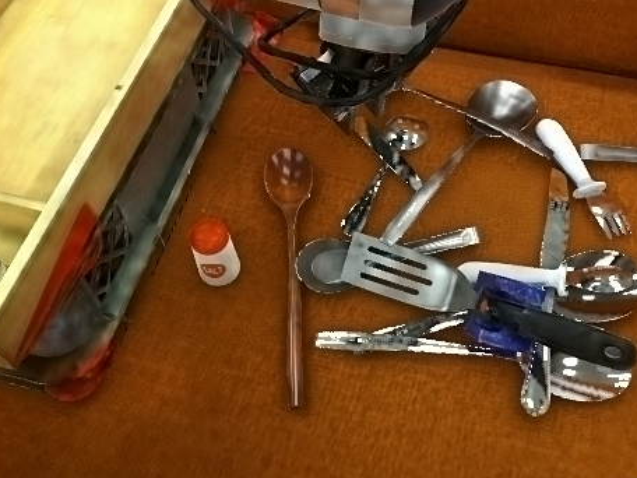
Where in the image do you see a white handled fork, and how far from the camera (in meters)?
(556, 137), 0.594 meters

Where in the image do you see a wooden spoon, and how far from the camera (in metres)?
(285,194), 0.586 metres

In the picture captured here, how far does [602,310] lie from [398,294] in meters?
0.159

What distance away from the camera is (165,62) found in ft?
1.633

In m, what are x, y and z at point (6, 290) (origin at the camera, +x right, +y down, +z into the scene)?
(-0.169, 0.028, 0.375)

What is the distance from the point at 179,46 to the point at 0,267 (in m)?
0.210

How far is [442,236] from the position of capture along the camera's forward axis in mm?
548

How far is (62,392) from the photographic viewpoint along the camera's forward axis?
1.635 ft

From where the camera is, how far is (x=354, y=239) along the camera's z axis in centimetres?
53.5

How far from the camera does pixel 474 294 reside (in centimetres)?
49.3

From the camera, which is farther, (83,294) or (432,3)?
(83,294)

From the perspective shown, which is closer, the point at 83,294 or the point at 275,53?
the point at 275,53

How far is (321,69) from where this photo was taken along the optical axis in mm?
407

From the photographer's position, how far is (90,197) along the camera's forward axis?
0.435m

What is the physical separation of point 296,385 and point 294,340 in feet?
0.116

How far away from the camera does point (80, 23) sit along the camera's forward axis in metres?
0.539

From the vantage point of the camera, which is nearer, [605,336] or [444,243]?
[605,336]

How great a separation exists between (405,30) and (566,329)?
8.81 inches

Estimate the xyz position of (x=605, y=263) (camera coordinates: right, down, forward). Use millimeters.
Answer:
(232, 20, 528)
